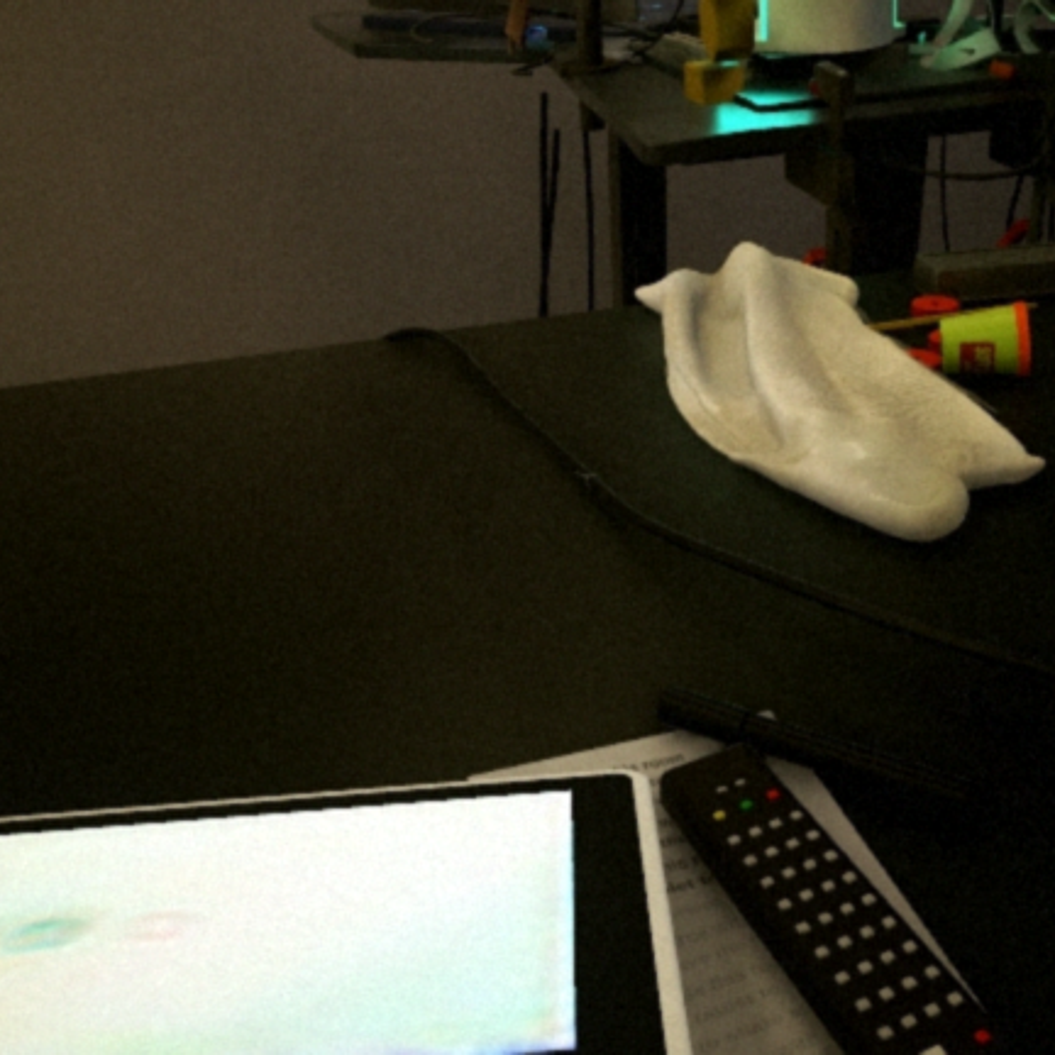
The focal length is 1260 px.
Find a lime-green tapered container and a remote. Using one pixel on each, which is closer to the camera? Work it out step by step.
Lime-green tapered container: pixel (987, 352), depth ≈ 84.4 cm
Remote: pixel (904, 992), depth ≈ 39.0 cm
Compare the depths: 39.0 < 84.4
Closer: remote
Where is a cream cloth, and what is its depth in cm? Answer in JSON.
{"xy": [768, 326], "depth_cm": 84.3}
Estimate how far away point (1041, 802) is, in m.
0.491
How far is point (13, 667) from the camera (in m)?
0.608
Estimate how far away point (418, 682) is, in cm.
58.2
